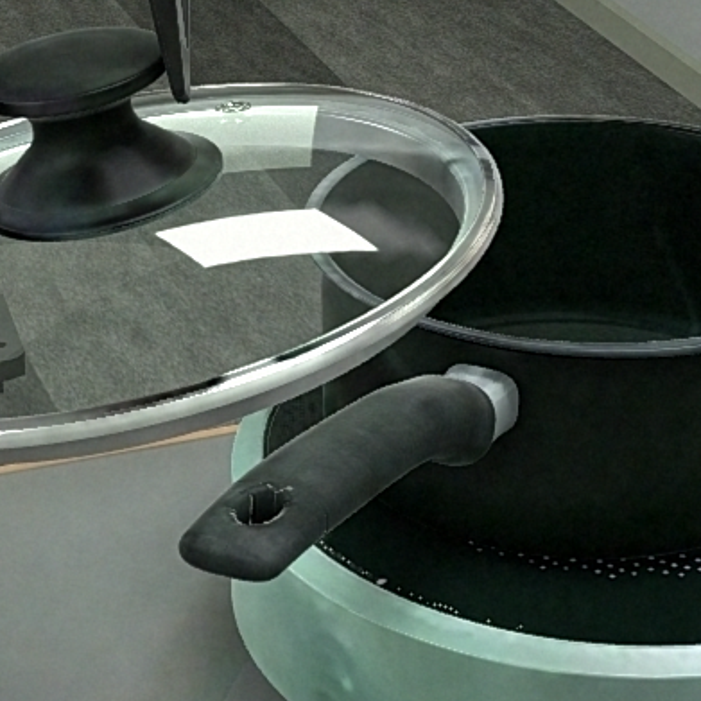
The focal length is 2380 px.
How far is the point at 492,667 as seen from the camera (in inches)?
28.30

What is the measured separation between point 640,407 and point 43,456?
0.839 feet

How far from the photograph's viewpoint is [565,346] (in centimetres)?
70.7

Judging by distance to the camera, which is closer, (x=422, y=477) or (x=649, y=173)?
(x=422, y=477)

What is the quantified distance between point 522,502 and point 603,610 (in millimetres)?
42

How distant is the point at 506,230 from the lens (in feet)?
2.90

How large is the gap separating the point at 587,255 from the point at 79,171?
363mm

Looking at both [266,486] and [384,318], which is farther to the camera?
[266,486]

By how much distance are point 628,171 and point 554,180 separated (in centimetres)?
2.7

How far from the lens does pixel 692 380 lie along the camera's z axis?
0.72m

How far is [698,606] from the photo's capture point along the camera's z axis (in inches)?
28.85

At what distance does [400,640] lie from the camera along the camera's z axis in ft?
2.40

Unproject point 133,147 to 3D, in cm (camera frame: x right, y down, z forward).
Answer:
(-5.1, -4.8, 56.7)

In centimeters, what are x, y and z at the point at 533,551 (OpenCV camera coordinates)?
(5.8, 6.3, 75.1)

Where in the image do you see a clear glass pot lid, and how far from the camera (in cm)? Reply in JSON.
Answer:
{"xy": [325, 223], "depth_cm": 55.2}

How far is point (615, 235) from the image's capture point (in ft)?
2.91

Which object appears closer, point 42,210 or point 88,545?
point 42,210

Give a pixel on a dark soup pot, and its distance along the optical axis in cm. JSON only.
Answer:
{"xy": [635, 337], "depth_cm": 88.7}

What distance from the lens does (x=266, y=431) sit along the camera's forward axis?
32.63 inches
